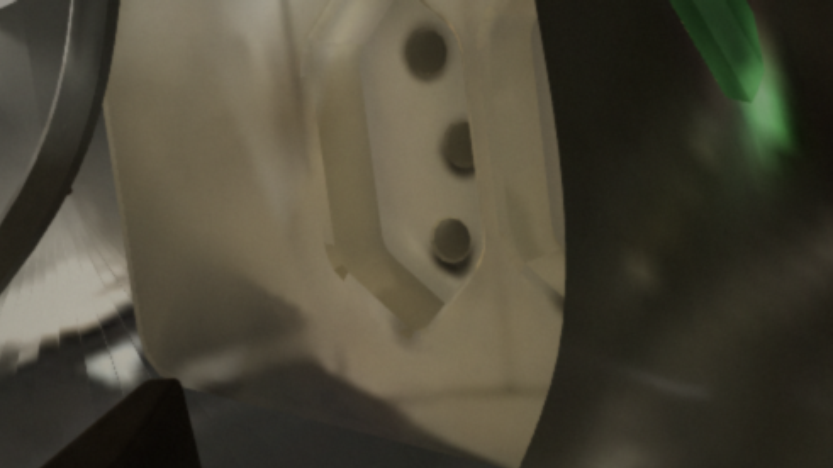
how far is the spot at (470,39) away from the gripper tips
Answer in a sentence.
The spot at (470,39) lies roughly 3.5 cm from the fingertips.
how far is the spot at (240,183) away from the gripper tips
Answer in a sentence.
The spot at (240,183) lies roughly 3.4 cm from the fingertips.
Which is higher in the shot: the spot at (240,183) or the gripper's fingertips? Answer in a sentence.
In the shot, the spot at (240,183) appears higher than the gripper's fingertips.
